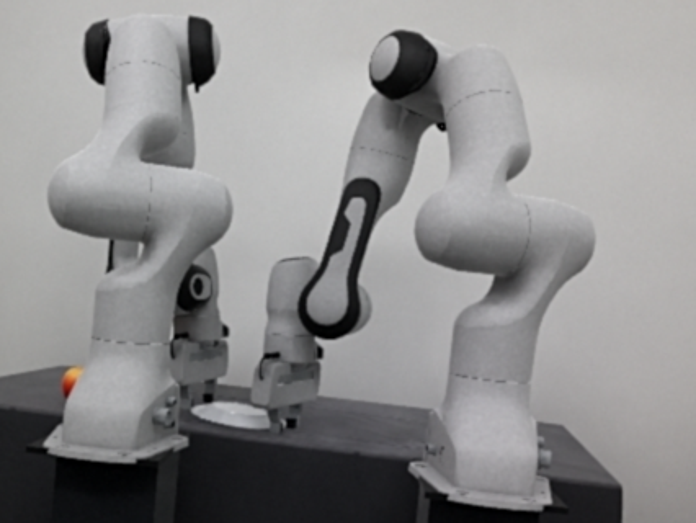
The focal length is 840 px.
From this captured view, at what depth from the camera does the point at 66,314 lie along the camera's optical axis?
6.825 feet

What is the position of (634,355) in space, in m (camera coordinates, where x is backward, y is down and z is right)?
(-1.935, 0.215, 0.642)

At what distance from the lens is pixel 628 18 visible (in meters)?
1.97

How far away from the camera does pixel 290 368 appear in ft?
4.59

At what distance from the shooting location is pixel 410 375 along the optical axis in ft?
6.51

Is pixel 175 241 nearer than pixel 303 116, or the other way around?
pixel 175 241

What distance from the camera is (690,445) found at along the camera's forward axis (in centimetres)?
191.4

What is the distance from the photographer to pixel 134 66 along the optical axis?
118.6 centimetres

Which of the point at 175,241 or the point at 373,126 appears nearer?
the point at 175,241

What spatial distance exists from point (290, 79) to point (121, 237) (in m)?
1.01

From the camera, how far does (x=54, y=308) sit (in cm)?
208.4

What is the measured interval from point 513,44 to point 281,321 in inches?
38.07

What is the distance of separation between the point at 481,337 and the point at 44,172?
141.2 cm

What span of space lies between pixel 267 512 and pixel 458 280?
84.5 cm

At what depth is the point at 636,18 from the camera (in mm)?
1968

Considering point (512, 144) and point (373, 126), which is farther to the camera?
point (373, 126)

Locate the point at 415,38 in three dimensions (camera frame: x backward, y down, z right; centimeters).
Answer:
(-127.7, -32.5, 9.7)
